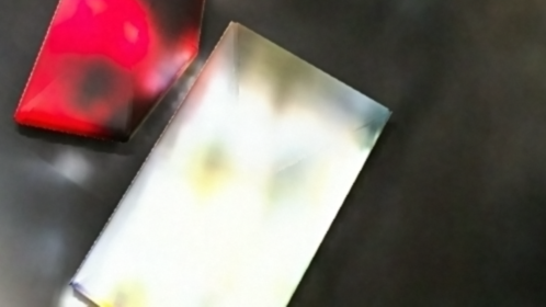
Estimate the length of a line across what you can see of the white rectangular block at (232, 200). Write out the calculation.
Real size ~ 3.7 cm
Opposite edges: (151, 150), (315, 251)
Apparent size = sqrt((315 - 151)**2 + (251 - 150)**2) = 193 px
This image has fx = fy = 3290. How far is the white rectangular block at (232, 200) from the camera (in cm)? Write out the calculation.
Depth = focal length * real size / apparent size = 3290 * 3.7 / 193 = 63.1 cm
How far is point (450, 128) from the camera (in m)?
0.65
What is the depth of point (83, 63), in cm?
63.3
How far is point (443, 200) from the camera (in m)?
0.64
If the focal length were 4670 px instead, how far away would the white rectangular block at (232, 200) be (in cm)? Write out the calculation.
Depth = focal length * real size / apparent size = 4670 * 3.7 / 193 = 89.5 cm
